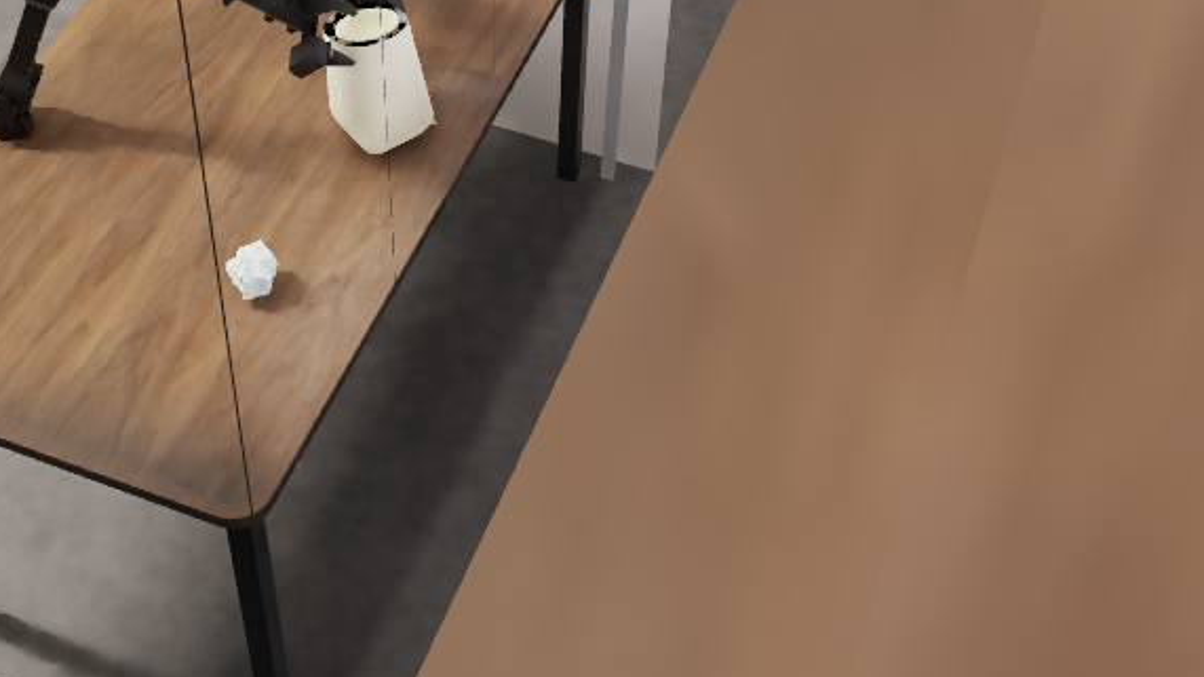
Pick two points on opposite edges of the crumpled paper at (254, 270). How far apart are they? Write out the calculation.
True span ≈ 7.4 cm
Endpoints: (239, 249), (269, 291)
Span in the image = √((269 − 239)² + (291 − 249)²) = 52 px
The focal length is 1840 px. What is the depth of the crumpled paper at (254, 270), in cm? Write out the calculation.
Depth = focal length × true span / span in the image = 1840 × 7.4 / 52 = 261.8 cm
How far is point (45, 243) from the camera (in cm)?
270.5
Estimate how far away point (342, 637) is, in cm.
307.7
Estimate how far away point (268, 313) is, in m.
2.621
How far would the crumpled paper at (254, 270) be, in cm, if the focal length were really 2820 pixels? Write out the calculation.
Depth = focal length × true span / span in the image = 2820 × 7.4 / 52 = 401.3 cm
